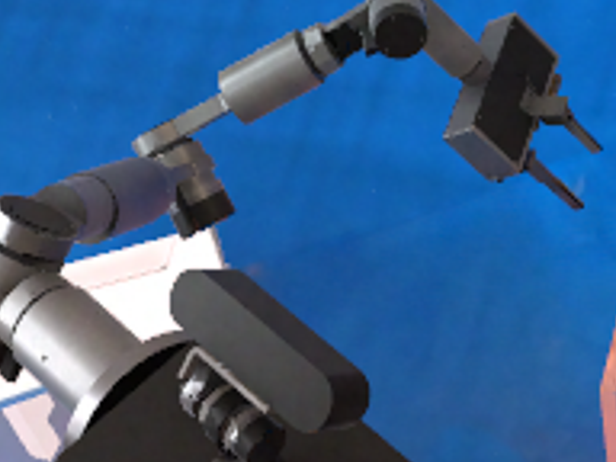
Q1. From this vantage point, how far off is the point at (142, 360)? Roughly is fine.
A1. 1.4 metres

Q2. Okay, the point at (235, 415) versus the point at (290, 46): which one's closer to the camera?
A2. The point at (235, 415)

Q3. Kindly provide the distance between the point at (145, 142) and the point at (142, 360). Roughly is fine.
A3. 0.5 metres

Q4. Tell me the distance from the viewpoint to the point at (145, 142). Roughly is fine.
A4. 1.8 metres

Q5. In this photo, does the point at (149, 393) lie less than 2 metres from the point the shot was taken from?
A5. Yes

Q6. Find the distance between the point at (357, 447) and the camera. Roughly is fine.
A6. 1.3 metres

